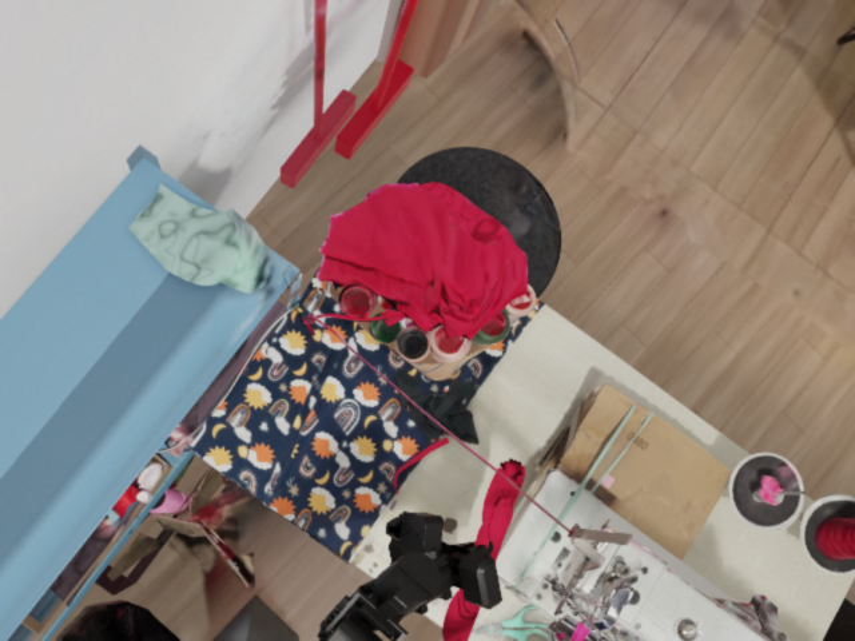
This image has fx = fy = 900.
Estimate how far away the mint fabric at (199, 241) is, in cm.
132.5
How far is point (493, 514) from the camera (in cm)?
121.4
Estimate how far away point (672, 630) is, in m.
1.170
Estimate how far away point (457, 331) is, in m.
1.379
